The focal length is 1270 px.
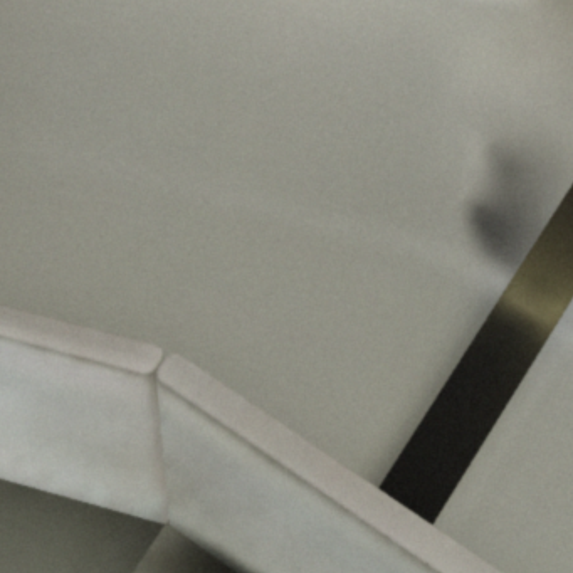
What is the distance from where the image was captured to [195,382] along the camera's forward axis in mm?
104

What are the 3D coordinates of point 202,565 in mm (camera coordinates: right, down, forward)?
(-10, 35, 157)

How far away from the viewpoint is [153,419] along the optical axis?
0.12 m

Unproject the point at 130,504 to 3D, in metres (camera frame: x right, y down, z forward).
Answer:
(-0.019, 0.027, 0.155)

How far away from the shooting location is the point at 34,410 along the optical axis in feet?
0.41

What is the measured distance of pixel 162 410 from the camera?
0.366 ft

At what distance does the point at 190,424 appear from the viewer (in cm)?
10.9

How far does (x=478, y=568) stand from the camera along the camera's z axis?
0.10m

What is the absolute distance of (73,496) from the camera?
6.28 inches

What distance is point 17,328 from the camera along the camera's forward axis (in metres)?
0.10

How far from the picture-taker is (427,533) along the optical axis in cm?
10.0
